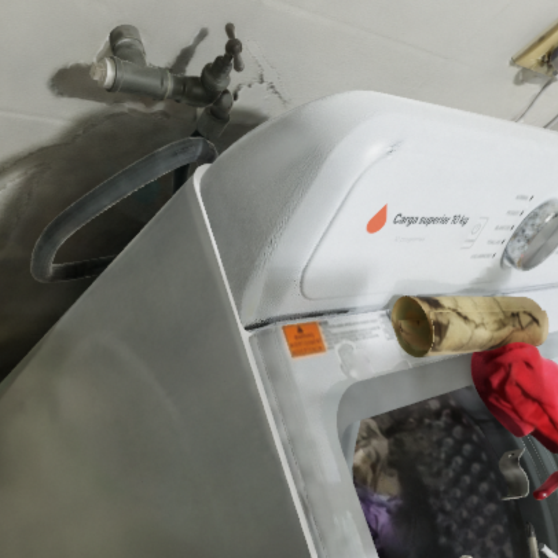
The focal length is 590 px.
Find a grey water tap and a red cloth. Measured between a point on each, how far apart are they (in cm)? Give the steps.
Grey water tap: pixel (217, 103), depth ≈ 55.0 cm
Red cloth: pixel (546, 414), depth ≈ 53.1 cm
Difference in the image plane ≈ 41.4 cm
Depth difference = 55.0 - 53.1 = 1.9 cm
Straight-line distance = sqrt(difference in the image plane^2 + depth difference^2) = sqrt(41.4^2 + 1.9^2) = 41.4 cm
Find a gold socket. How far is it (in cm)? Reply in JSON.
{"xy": [528, 58], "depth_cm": 73.3}
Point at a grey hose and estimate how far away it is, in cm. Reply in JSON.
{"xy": [79, 270], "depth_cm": 62.0}
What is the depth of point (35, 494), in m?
0.785
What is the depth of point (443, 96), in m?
0.776
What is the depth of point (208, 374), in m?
0.450
